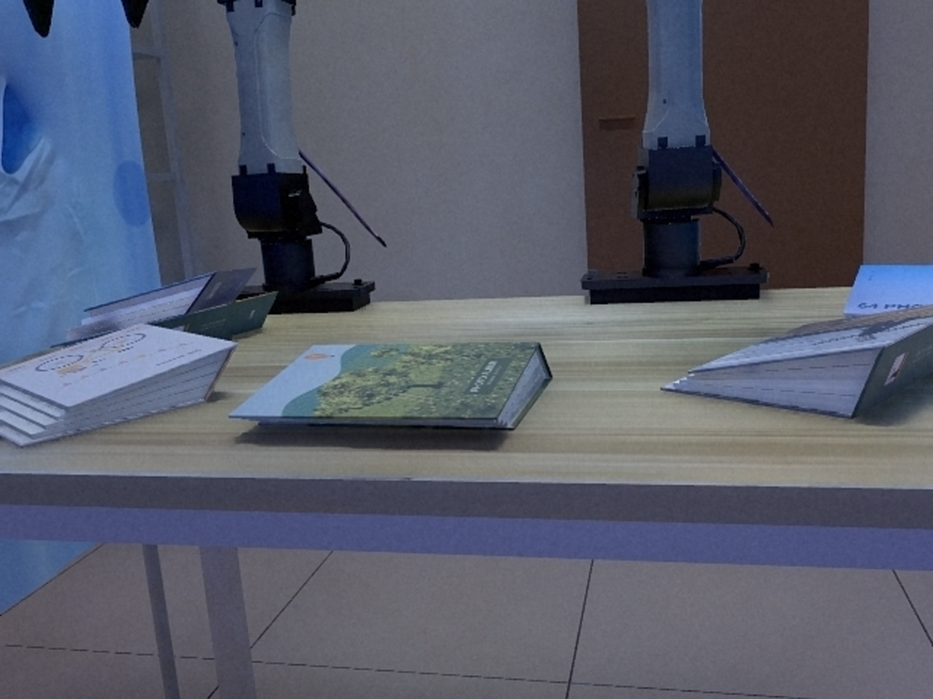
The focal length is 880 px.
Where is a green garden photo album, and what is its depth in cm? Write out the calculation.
Pixel: (368, 377)
Opposite edges: (264, 386), (546, 386)
Apparent span = 546 − 264 = 282 px
True span ≈ 19.8 cm
Distance from the camera = focal length × true span ÷ apparent span = 880 × 19.8 ÷ 282 = 61.8 cm
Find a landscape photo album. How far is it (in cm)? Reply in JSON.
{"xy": [885, 351], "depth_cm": 49.8}
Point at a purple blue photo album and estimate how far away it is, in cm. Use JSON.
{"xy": [130, 310], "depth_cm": 82.7}
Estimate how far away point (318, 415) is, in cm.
53.8
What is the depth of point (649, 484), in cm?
44.0
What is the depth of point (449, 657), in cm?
165.6
